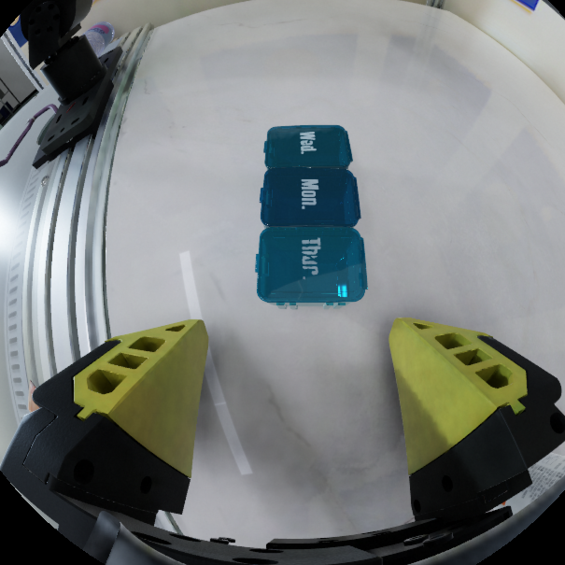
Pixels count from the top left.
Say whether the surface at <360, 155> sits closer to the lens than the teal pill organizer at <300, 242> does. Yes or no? No
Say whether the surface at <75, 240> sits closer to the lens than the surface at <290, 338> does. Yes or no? No
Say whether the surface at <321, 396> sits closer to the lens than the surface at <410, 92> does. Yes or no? Yes
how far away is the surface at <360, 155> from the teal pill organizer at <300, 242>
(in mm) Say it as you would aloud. Eighty-three millimetres
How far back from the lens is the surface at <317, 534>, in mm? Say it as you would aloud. Eighty-three millimetres
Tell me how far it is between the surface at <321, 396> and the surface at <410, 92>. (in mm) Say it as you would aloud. Two hundred twenty-nine millimetres
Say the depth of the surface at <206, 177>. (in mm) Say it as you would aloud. One hundred thirty-three millimetres
